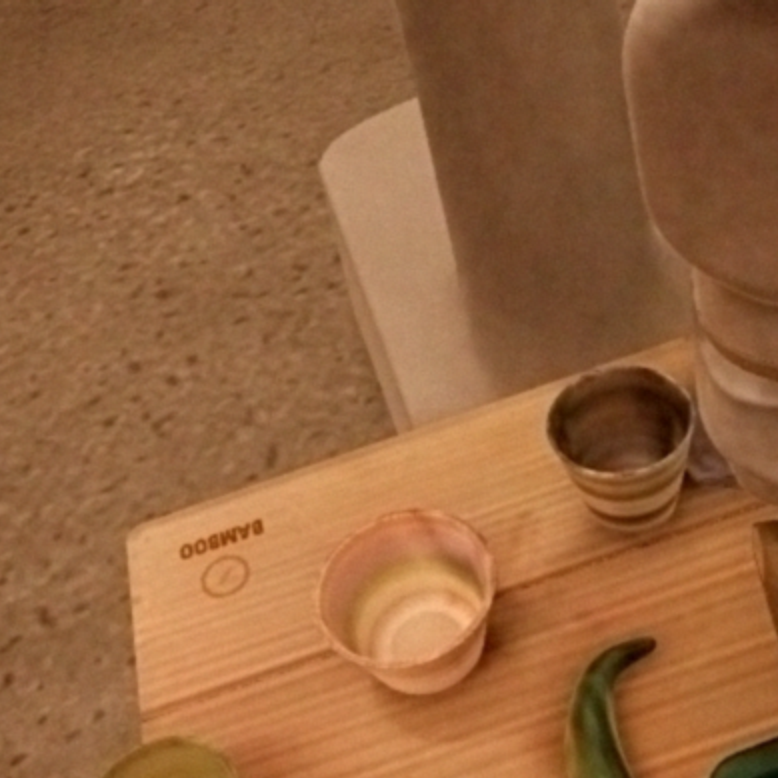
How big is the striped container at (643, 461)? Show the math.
Physical size ≈ 9.0 cm
Edge pixels: (598, 523), (633, 366)
Apparent size = √((633 − 598)² + (523 − 366)²) = 161 px
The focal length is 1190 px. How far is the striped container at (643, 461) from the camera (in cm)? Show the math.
Distance from the camera = focal length × physical size / apparent size = 1190 × 9.0 / 161 = 66.5 cm
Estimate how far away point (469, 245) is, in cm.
98.1
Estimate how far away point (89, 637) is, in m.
1.29
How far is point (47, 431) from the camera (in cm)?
153.2
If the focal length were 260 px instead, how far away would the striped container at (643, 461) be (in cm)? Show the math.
Distance from the camera = focal length × physical size / apparent size = 260 × 9.0 / 161 = 14.5 cm
